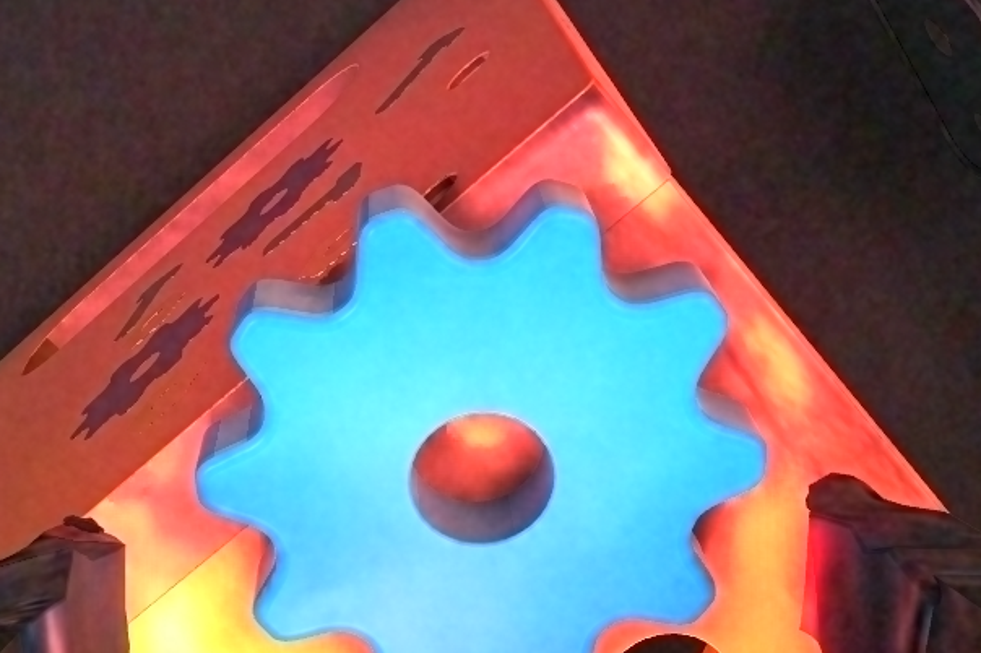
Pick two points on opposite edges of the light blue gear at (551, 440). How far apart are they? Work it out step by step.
Physical size ~ 5.3 cm
Opposite edges: (198, 454), (759, 433)
Size in pixels = sqrt((759 - 198)**2 + (454 - 433)**2) = 561 px
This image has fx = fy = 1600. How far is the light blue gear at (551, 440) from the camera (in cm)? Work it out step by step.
Distance = focal length * physical size / size in pixels = 1600 * 5.3 / 561 = 15.1 cm
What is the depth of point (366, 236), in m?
0.14
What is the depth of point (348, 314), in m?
0.14
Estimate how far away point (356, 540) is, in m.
0.15
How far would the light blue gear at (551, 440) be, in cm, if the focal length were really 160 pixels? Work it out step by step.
Distance = focal length * physical size / size in pixels = 160 * 5.3 / 561 = 1.5 cm
